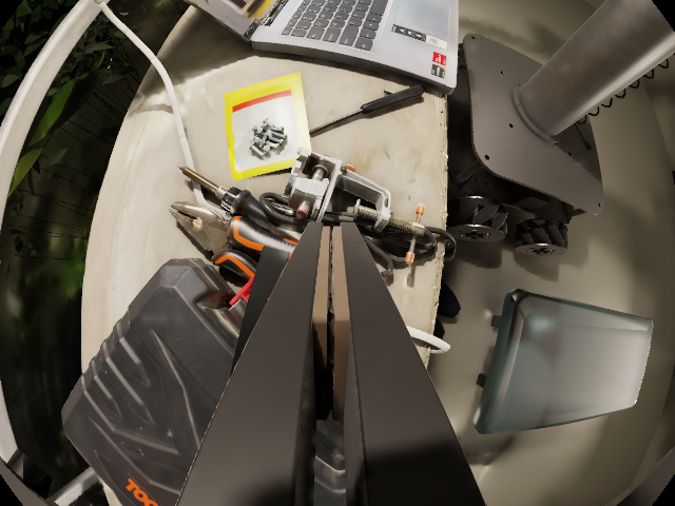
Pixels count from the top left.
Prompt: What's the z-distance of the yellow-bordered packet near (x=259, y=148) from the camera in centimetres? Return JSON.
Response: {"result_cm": 24}

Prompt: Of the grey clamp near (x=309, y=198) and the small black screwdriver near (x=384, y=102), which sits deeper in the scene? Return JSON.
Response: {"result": "small black screwdriver"}

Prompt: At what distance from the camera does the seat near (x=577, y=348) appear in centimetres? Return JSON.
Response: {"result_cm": 46}

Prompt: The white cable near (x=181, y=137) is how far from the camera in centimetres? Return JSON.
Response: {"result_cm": 23}

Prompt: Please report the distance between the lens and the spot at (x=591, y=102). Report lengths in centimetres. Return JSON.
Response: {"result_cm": 35}

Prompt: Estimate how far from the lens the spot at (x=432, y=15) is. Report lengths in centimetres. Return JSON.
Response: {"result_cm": 26}

